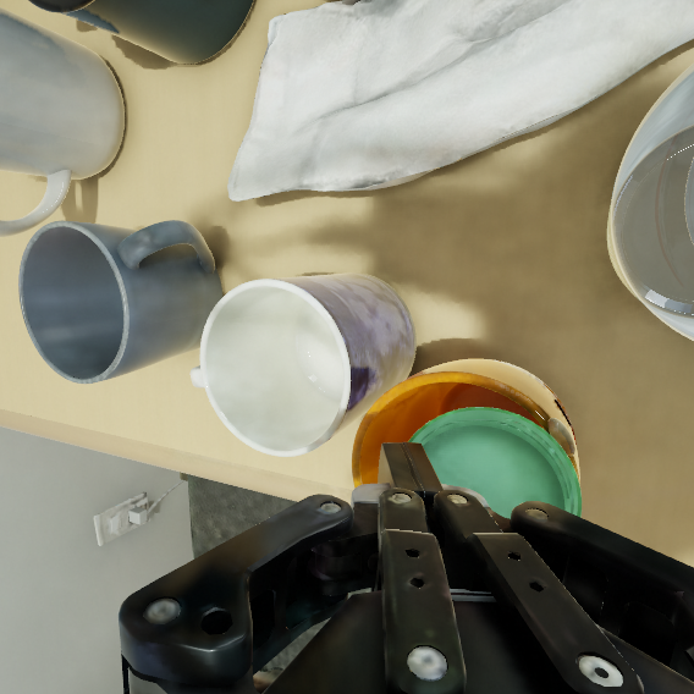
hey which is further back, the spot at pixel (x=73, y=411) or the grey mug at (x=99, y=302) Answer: spot at pixel (x=73, y=411)
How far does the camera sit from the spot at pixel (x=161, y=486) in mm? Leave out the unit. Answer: 1006
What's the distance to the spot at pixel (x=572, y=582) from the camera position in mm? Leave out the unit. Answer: 122
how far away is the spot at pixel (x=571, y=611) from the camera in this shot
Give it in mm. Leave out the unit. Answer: 85
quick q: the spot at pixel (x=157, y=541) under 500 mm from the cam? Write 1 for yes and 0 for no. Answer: 0
